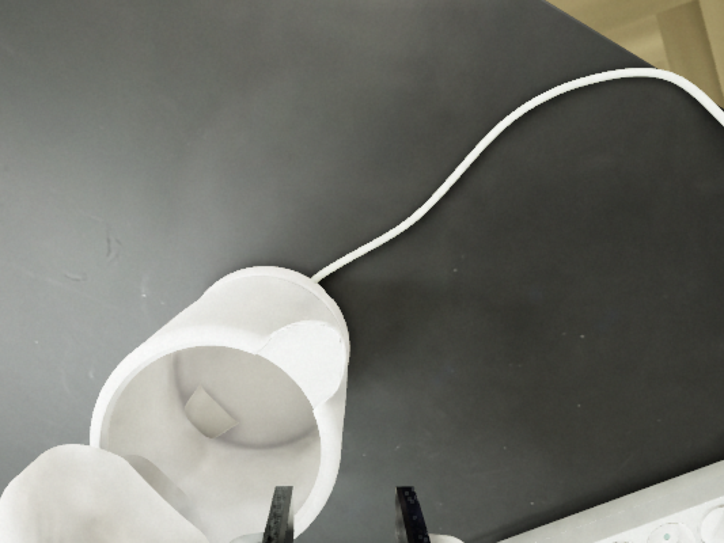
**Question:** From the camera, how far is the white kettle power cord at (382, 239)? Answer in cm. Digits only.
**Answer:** 40

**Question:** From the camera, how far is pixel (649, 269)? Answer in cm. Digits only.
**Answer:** 42

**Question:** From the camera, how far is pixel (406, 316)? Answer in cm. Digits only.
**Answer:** 41

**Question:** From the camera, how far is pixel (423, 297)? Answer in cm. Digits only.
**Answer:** 41

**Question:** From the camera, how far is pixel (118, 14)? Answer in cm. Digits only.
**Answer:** 37

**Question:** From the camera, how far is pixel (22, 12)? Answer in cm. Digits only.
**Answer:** 37

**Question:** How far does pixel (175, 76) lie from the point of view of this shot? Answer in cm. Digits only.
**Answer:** 38

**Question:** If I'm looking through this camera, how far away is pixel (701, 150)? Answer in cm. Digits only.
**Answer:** 41

